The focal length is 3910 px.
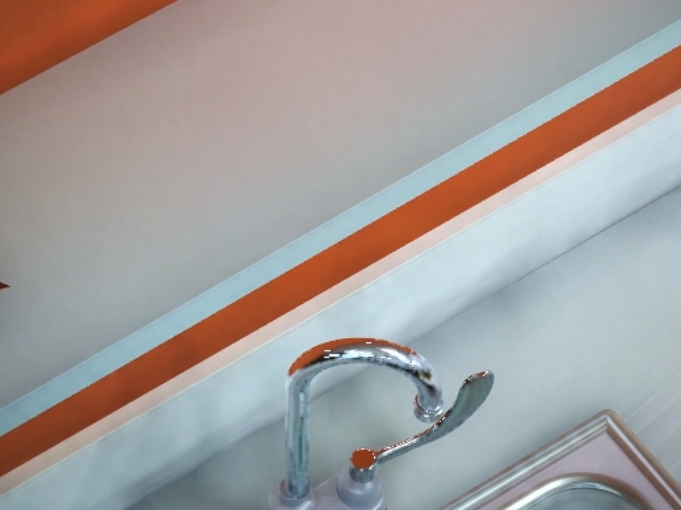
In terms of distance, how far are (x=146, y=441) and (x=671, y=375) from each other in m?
0.388

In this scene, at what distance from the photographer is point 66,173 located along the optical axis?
225.2cm

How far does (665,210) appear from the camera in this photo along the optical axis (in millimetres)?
2861

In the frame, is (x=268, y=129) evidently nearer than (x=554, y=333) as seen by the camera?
Yes

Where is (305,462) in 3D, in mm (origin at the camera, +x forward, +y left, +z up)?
(2610, 24, -138)

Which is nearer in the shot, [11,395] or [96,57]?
[11,395]

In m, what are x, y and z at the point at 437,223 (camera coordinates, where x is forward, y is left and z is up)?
(2.720, -0.068, 0.022)

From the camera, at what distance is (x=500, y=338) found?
110.05 inches

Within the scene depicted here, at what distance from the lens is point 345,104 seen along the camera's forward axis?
2278mm

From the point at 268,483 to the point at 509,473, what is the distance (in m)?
0.168

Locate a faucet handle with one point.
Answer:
(471, 395)

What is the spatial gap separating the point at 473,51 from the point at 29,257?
0.965ft

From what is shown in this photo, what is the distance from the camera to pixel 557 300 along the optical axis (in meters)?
2.814

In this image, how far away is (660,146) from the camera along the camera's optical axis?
2.812 meters

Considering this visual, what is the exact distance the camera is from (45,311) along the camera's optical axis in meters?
2.190

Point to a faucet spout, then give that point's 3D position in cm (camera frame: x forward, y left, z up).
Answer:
(295, 451), at (259.5, 3.0, -13.1)

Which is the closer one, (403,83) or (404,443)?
(403,83)

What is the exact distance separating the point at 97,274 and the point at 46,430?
41.1cm

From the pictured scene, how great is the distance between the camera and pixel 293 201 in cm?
223.4
